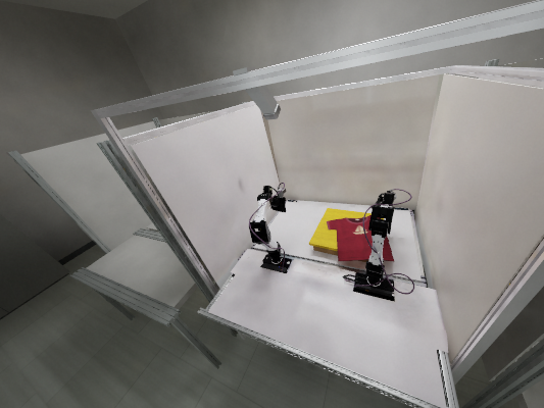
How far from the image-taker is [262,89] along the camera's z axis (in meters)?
0.476

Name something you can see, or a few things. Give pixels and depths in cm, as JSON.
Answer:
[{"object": "yellow rectangular slab", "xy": [319, 238], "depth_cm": 130.1}]

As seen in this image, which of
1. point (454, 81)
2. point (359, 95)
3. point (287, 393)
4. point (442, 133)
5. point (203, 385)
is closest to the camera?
point (454, 81)

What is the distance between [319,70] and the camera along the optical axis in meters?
0.355

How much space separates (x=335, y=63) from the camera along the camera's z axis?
0.338 m

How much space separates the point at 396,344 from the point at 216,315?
2.991ft

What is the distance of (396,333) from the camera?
0.805 m

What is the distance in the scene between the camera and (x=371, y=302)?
94.1cm

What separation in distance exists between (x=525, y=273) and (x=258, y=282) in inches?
44.26

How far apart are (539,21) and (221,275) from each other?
1485 mm

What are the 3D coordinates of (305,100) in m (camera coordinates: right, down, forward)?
(0.270, -0.784, 1.420)

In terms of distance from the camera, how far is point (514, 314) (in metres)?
0.433

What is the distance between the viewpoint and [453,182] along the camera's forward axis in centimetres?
77.7

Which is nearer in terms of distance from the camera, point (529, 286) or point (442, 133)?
point (529, 286)

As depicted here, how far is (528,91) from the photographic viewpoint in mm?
400

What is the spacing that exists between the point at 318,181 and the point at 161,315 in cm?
148.6

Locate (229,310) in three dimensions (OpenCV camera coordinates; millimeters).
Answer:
(-230, 606, 1118)

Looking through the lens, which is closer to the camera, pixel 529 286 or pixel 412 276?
pixel 529 286
